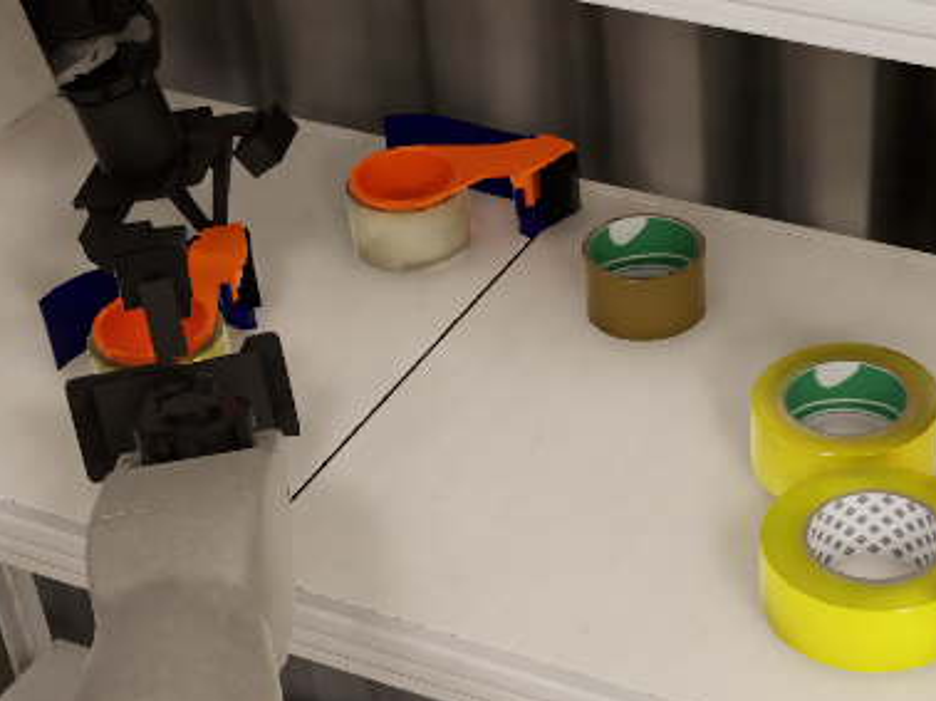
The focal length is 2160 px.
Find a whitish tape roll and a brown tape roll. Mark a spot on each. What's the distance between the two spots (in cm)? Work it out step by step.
Whitish tape roll: pixel (385, 243), depth ≈ 154.7 cm
Brown tape roll: pixel (642, 291), depth ≈ 145.8 cm
Difference across the image ≈ 19.0 cm
Depth difference = 154.7 − 145.8 = 8.9 cm
Straight-line distance = √(difference across the image² + depth difference²) = √(19.0² + 8.9²) = 21.0 cm
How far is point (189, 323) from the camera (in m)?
1.469
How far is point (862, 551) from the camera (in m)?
1.308
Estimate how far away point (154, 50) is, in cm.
137.2
